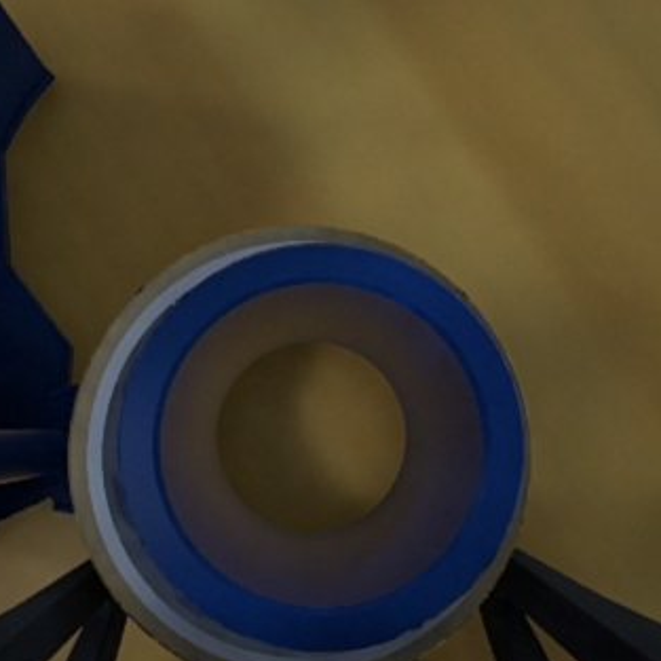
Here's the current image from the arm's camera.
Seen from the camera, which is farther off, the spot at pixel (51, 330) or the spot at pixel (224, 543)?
It's the spot at pixel (51, 330).

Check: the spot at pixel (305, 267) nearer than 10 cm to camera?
Yes.

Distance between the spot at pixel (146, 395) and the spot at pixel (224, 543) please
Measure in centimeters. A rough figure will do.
Looks like 4 cm.

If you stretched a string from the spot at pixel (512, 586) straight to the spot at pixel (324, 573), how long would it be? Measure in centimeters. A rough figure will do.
About 4 cm apart.

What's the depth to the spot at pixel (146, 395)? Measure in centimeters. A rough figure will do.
Somewhere near 7 cm.

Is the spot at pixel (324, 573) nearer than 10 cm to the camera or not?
Yes.

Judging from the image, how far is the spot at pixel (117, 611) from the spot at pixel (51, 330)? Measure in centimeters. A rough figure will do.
About 8 cm, straight-line.

